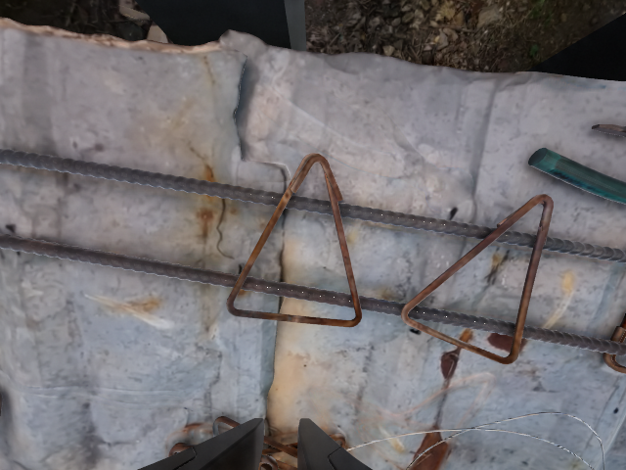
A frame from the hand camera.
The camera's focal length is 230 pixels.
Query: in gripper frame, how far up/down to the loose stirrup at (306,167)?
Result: Up by 13.4 centimetres
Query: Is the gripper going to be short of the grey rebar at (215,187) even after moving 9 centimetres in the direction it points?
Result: No
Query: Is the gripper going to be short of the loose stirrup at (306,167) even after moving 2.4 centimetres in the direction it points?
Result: Yes
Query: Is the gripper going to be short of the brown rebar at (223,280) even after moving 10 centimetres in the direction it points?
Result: No
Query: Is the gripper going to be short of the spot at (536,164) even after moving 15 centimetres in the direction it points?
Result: No
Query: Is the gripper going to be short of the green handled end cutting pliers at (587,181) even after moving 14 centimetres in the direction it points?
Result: No
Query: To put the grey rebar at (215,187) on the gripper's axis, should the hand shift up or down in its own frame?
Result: Up
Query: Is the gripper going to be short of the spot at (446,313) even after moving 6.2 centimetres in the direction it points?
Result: Yes
